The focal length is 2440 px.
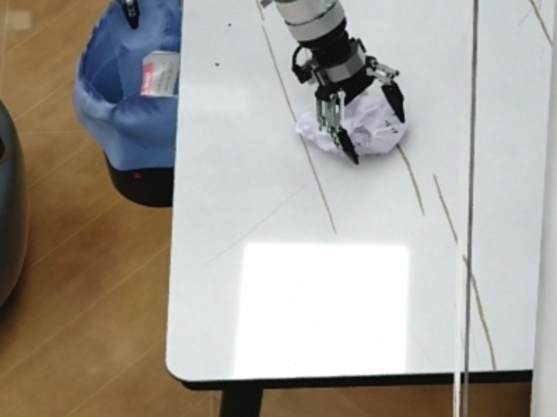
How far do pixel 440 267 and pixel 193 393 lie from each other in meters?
0.929

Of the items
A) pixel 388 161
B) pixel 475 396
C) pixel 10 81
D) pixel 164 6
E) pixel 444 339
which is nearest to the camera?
pixel 444 339

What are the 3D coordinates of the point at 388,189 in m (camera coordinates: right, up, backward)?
(0.144, 0.025, -3.201)

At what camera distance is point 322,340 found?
3038 mm

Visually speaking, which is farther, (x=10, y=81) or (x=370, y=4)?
(x=10, y=81)

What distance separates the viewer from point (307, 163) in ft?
10.624

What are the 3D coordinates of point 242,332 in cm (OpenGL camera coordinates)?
(-4.5, -15.5, -305.2)

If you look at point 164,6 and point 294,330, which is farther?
point 164,6

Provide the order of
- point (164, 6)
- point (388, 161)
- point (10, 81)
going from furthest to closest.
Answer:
point (10, 81)
point (164, 6)
point (388, 161)

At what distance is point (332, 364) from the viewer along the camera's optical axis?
301.2 centimetres

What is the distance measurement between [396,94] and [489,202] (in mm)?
190

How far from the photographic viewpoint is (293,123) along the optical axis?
10.783 ft

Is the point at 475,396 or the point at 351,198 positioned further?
the point at 475,396

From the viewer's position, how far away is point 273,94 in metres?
3.325

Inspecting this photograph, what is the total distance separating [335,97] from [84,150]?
4.036 ft

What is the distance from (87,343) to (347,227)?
3.185ft

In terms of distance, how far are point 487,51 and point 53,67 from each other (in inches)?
50.88

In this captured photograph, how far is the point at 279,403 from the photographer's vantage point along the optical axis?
392.1 centimetres

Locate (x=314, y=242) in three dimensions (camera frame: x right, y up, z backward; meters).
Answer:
(0.046, -0.044, -3.145)

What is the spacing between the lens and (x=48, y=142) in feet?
14.197

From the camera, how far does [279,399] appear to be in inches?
154.61

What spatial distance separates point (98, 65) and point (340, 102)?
56.2 cm

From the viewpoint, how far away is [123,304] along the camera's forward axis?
4.073 m
